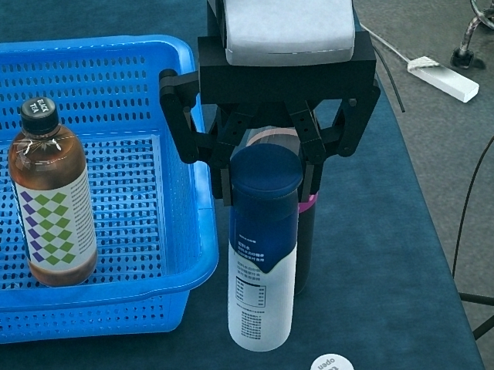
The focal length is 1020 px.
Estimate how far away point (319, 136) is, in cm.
63.5
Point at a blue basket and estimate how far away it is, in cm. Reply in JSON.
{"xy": [186, 194], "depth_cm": 92.8}
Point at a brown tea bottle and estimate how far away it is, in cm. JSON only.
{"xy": [45, 206], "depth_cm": 85.5}
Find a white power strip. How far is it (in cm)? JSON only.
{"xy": [444, 75], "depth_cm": 244.0}
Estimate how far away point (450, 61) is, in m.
2.493
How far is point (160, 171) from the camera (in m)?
1.061
